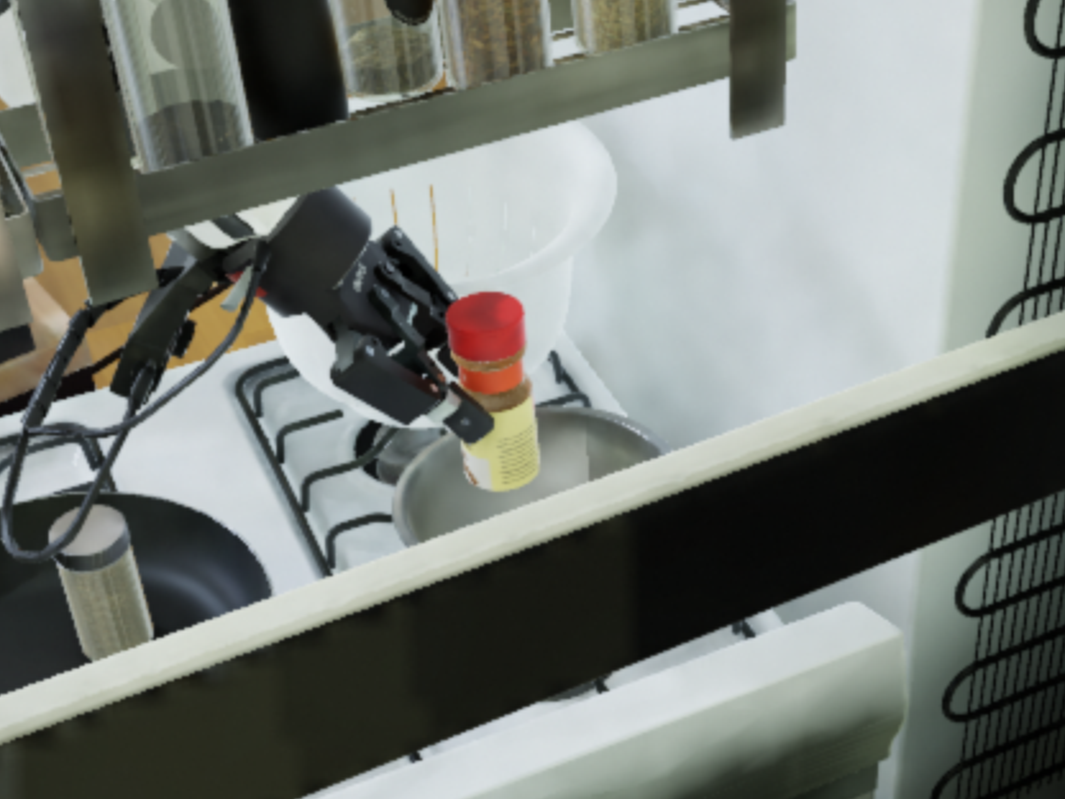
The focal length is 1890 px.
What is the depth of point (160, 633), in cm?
116.2
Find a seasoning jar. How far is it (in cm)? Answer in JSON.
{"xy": [513, 457], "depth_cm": 109.4}
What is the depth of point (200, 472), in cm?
132.8
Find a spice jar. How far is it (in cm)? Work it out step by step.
Pixel: (165, 113)
Endpoints: (117, 81), (237, 54)
Size in the image = sqrt((237 - 117)^2 + (81 - 54)^2) = 123 px
True size: about 4.3 cm
Depth = focal length * true size / size in the image = 1890 * 4.3 / 123 = 66.1 cm
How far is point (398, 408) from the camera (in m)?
1.03
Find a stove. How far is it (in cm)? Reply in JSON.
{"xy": [244, 377], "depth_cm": 141.0}
